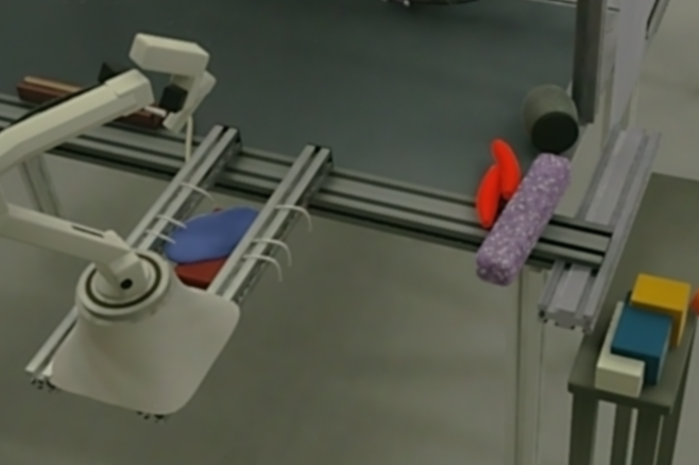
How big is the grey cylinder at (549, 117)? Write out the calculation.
Real span ~ 8.2 cm
Endpoints: (539, 86), (561, 152)
Apparent span = sqrt((561 - 539)**2 + (152 - 86)**2) = 70 px
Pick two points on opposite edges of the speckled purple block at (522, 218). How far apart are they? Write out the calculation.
Real span ~ 4.8 cm
Endpoints: (505, 208), (542, 230)
Apparent span = sqrt((542 - 505)**2 + (230 - 208)**2) = 43 px
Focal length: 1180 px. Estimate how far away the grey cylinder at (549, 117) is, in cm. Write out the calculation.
Depth = focal length * real span / apparent span = 1180 * 8.2 / 70 = 138.2 cm
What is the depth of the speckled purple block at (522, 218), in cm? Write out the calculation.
Depth = focal length * real span / apparent span = 1180 * 4.8 / 43 = 131.7 cm
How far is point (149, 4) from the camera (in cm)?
163.9
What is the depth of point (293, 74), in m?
1.509
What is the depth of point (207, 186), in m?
1.354
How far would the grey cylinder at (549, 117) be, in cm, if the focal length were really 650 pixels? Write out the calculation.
Depth = focal length * real span / apparent span = 650 * 8.2 / 70 = 76.1 cm
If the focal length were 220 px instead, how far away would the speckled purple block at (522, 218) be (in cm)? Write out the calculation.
Depth = focal length * real span / apparent span = 220 * 4.8 / 43 = 24.6 cm
